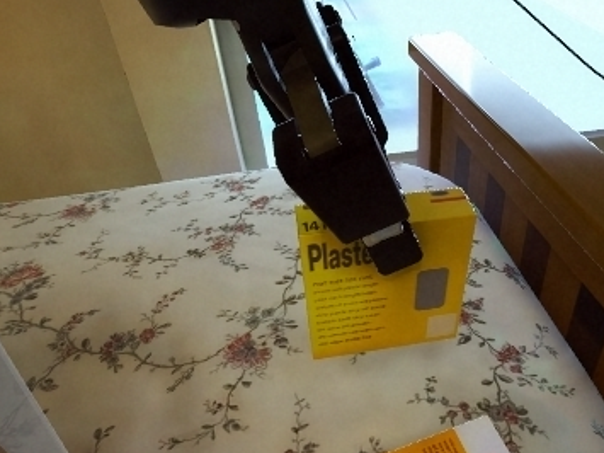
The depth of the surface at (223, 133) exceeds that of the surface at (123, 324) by four hundred thirty-seven millimetres.
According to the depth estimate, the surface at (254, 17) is one hundred forty-seven millimetres from the camera.
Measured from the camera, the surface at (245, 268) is four hundred ninety-four millimetres away.
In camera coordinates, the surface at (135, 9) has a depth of seven hundred eighty-seven millimetres.
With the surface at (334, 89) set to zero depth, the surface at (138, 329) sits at two hundred ninety-two millimetres.
